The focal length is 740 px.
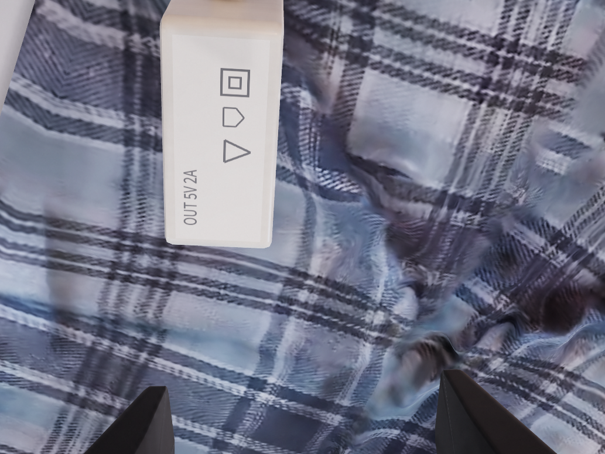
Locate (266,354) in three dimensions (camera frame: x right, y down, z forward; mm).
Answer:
(-11, 40, 233)

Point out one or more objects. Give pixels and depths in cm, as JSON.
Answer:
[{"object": "small white block", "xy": [221, 170], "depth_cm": 15.0}]

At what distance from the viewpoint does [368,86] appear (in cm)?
19.0

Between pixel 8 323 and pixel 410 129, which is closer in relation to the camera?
pixel 410 129

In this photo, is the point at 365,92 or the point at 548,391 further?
the point at 548,391

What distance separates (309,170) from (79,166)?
0.06 metres

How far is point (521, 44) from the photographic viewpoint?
0.607 feet

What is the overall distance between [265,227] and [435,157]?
0.06 m

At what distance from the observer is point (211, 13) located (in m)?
0.14

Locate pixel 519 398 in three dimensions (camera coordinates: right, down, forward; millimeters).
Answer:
(72, 57, 247)

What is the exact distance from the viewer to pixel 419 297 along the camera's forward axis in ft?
0.73

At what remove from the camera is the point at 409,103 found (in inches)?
7.57

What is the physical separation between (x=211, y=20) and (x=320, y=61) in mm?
54

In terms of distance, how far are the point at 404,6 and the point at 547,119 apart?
50 millimetres

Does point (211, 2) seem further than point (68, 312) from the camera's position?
No

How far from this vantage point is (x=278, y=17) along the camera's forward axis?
14.1 cm

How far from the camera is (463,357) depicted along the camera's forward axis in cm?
23.4

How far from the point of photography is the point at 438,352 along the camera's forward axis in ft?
0.78
